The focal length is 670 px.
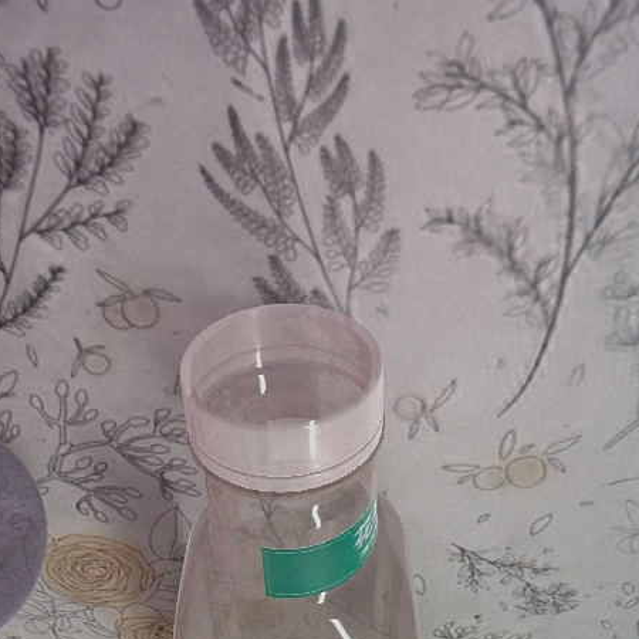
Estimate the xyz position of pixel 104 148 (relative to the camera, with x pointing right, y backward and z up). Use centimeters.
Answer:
(-4.4, -13.5, 3.5)

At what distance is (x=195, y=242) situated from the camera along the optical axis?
0.487ft

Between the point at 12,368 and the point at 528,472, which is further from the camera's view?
the point at 528,472

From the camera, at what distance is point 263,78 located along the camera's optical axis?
128 mm

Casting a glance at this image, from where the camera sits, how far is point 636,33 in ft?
0.412

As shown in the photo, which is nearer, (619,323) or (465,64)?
(465,64)

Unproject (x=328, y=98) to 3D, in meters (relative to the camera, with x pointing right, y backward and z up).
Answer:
(0.002, -0.131, 0.043)

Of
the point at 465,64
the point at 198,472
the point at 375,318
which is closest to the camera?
the point at 465,64

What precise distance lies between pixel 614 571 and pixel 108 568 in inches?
6.43

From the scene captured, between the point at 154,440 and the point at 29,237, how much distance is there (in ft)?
0.218

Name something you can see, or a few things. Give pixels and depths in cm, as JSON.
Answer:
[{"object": "clear plastic bottle", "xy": [256, 590], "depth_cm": 14.5}]

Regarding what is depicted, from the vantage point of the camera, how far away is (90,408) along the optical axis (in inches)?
6.95

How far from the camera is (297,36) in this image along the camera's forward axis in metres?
0.124

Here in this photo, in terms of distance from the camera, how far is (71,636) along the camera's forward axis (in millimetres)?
241

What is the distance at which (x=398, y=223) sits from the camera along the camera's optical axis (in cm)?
14.7

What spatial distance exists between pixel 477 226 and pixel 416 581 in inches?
5.12

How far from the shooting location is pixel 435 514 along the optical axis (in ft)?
0.667

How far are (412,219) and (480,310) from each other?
0.030m
